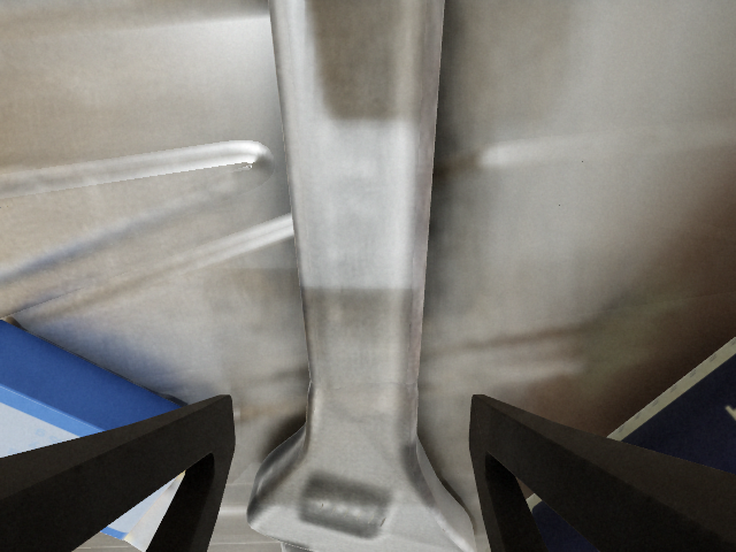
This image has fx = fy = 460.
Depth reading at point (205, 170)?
Approximately 104mm.
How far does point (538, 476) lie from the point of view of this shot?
Approximately 70mm.
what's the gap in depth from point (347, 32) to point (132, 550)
Just about 109mm.
